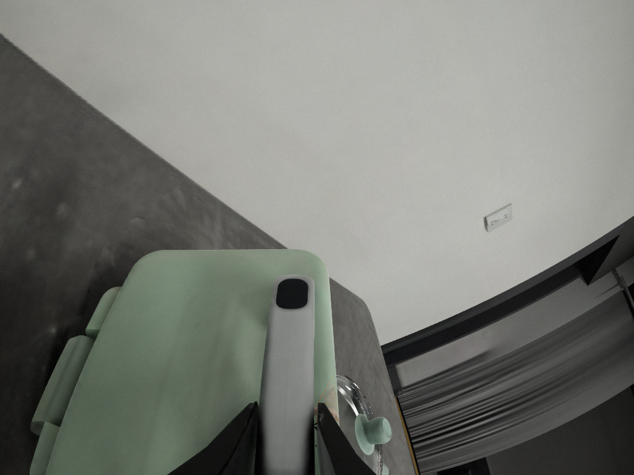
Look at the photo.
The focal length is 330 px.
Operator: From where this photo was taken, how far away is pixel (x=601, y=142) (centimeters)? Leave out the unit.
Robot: 65.9
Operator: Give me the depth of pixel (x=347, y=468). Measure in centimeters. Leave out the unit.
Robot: 8.3
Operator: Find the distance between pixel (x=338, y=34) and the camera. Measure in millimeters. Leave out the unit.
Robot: 393
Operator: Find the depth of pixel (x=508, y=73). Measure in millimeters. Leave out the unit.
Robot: 473
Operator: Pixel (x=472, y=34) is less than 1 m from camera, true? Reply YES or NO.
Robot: YES
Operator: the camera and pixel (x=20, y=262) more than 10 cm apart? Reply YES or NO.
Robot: YES
